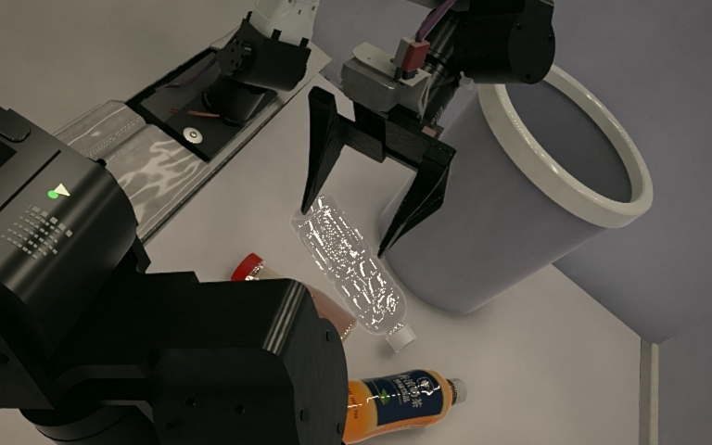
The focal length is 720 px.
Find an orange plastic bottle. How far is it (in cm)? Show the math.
Location: (384, 397)
Endpoints: (393, 374), (402, 430)
Apparent size = sqrt((402 - 393)^2 + (430 - 374)^2) = 57 px
Real size ≈ 5.9 cm
Distance from the camera = focal length * real size / apparent size = 720 * 5.9 / 57 = 74.5 cm
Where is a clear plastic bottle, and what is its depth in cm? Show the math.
Location: (376, 298)
Endpoints: (330, 282), (372, 252)
Apparent size = sqrt((372 - 330)^2 + (282 - 252)^2) = 52 px
Real size ≈ 6.3 cm
Distance from the camera = focal length * real size / apparent size = 720 * 6.3 / 52 = 87.2 cm
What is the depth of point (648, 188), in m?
0.872
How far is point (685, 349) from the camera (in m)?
1.182
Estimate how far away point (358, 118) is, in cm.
62.9
